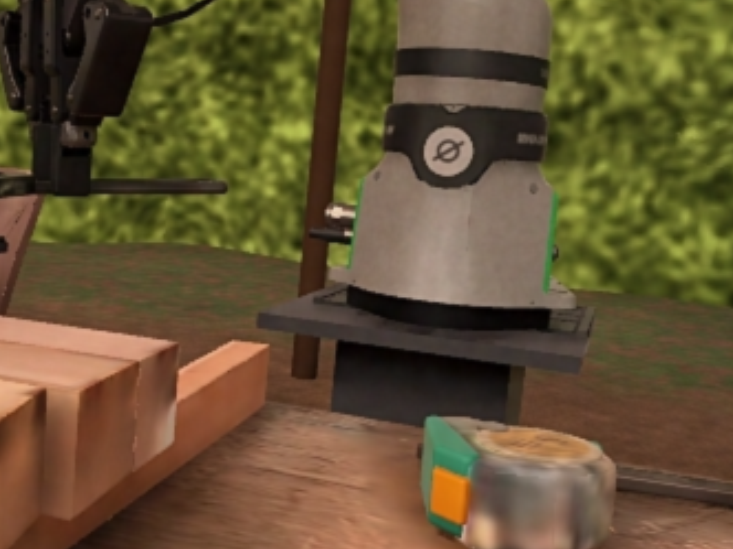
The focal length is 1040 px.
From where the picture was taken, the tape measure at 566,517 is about 35.8 cm away.
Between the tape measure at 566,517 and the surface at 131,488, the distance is 14.7 cm.
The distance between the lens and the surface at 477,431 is 40.0 cm.
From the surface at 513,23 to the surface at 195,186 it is 28.3 cm.
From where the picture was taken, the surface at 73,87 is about 50.5 cm away.
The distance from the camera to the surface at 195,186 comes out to 59.5 cm.
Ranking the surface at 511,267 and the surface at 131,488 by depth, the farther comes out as the surface at 511,267.
